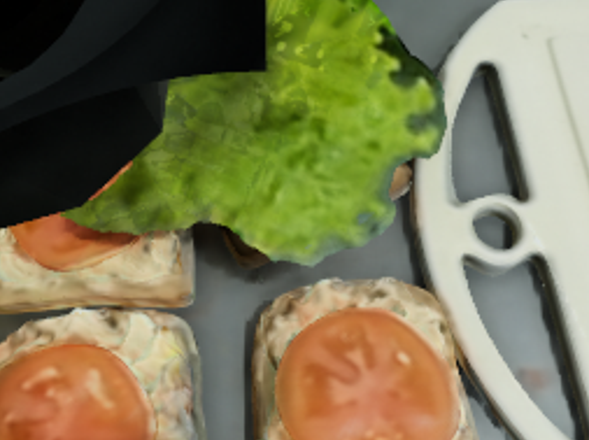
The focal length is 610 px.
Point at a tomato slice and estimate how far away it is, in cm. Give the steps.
Position in the image: (392, 420)
Edge pixels: (288, 434), (444, 356)
Size in the image = sqrt((444 - 288)^2 + (434 - 356)^2) = 174 px
Physical size: about 6.5 cm
Distance = focal length * physical size / size in the image = 610 * 6.5 / 174 = 22.8 cm
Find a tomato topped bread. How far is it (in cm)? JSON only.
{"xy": [17, 289], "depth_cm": 25.3}
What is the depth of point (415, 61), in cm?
24.7
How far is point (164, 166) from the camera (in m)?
0.239
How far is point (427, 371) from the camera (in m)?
0.225
